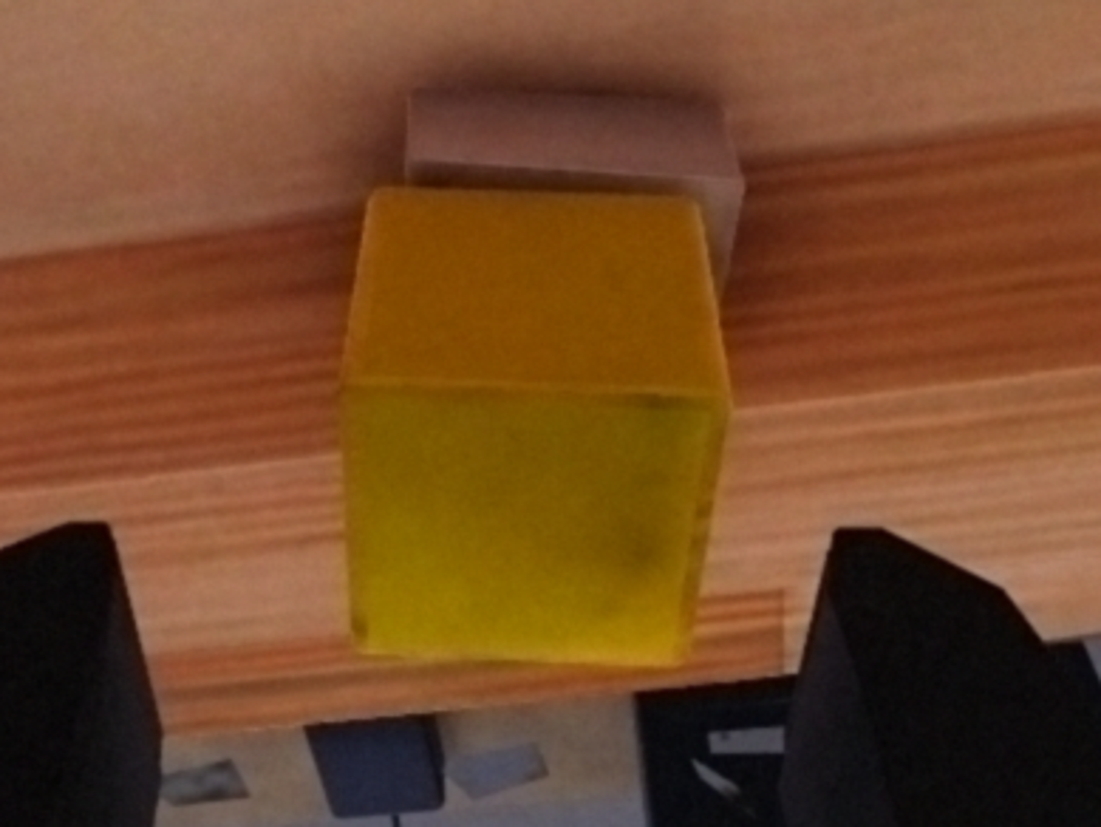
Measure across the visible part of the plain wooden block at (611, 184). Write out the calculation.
True size: about 3.0 cm
Opposite edges: (408, 141), (738, 212)
Apparent size = sqrt((738 - 408)^2 + (212 - 141)^2) = 338 px
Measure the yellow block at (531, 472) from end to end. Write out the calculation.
True size: about 4.0 cm
Opposite edges: (525, 659), (542, 193)
Apparent size = sqrt((542 - 525)^2 + (659 - 193)^2) = 466 px
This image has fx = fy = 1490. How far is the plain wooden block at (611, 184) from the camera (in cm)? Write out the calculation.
Depth = focal length * true size / apparent size = 1490 * 3.0 / 338 = 13.2 cm
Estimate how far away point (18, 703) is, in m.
0.09
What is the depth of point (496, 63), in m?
0.14
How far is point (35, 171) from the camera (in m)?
0.15
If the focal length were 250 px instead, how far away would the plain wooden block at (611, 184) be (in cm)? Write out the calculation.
Depth = focal length * true size / apparent size = 250 * 3.0 / 338 = 2.2 cm
